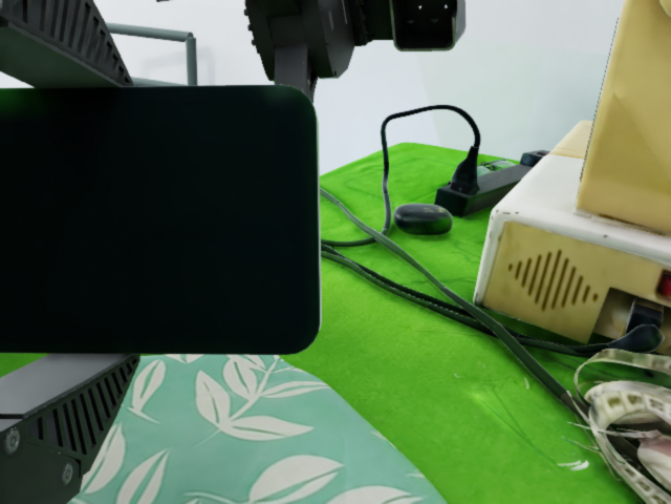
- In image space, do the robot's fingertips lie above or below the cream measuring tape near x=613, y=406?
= Above
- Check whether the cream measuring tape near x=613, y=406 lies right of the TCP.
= Yep
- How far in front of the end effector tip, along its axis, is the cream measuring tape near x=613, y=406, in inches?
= 3.9
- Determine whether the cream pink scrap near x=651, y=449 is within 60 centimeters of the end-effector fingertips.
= Yep
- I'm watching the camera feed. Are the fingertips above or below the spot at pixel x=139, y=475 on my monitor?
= Above
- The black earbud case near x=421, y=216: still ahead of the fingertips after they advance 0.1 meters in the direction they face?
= Yep
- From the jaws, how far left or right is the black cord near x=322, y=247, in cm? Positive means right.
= 5.7
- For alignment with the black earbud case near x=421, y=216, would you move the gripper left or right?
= right
